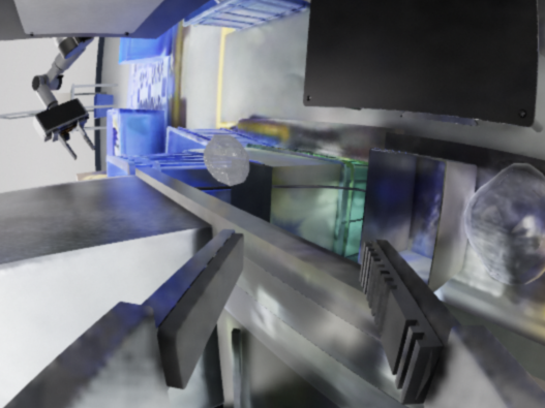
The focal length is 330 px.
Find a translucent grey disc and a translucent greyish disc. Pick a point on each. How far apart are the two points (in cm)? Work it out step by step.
Translucent grey disc: pixel (223, 156), depth ~ 42.8 cm
Translucent greyish disc: pixel (531, 225), depth ~ 46.3 cm
Offset across the image ~ 50.6 cm
Depth offset = 46.3 - 42.8 = 3.5 cm
Straight-line distance = sqrt(offset across the image**2 + depth offset**2) = sqrt(50.6**2 + 3.5**2) = 50.7 cm
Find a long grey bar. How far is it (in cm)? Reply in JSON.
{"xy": [237, 383], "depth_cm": 24.2}
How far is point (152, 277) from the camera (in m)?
0.212
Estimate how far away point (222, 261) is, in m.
0.071
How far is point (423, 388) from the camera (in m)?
0.045
